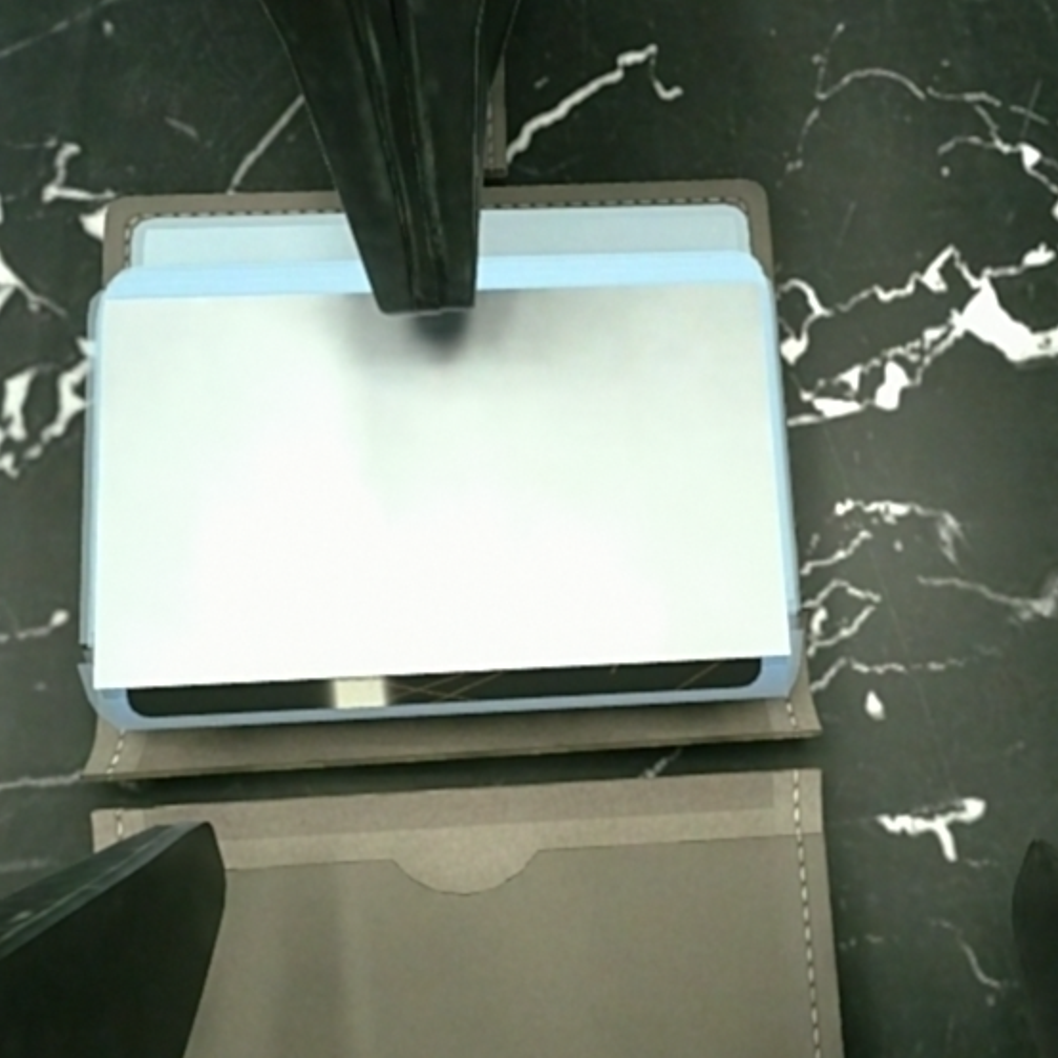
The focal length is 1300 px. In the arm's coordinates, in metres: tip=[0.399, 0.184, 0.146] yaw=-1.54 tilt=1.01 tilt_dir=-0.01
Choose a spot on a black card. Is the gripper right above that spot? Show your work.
Black card: pixel (325, 690)
Spot straight below the gripper: (598, 830)
Error right in the picture ≈ -0.037 m
Error up in the picture ≈ 0.019 m
Picture right, in the arm's axes = (cos(yaw), sin(yaw)) = (cos(-1.54), sin(-1.54)) = (0.031, -1.000)
Picture up, in the arm's axes = (-sin(yaw), cos(yaw)) = (1.000, 0.031)
Move = error right × picture right + error up × picture up = -0.037 × (0.031, -1.000) + 0.019 × (1.000, 0.031) = (0.018, 0.038) m
Goal = tip + move = (0.399, 0.184) + (0.018, 0.038) = (0.417, 0.222) m
Length of the move = √(0.018² + 0.038²) = 0.042 m
Lined up (within 0.02 m)? 0.042 ≥ 0.02, so no
